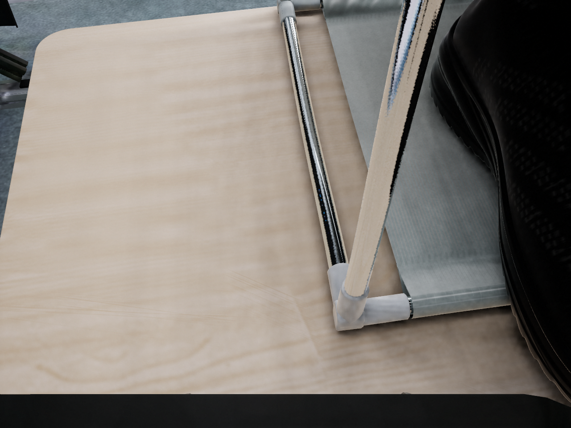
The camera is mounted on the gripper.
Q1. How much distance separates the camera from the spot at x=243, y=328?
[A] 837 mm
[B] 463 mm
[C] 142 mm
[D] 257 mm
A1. [D] 257 mm

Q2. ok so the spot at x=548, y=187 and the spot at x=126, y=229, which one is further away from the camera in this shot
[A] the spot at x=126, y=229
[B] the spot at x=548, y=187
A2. [A] the spot at x=126, y=229

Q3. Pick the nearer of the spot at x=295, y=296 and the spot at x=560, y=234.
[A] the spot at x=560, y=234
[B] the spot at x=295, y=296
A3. [A] the spot at x=560, y=234

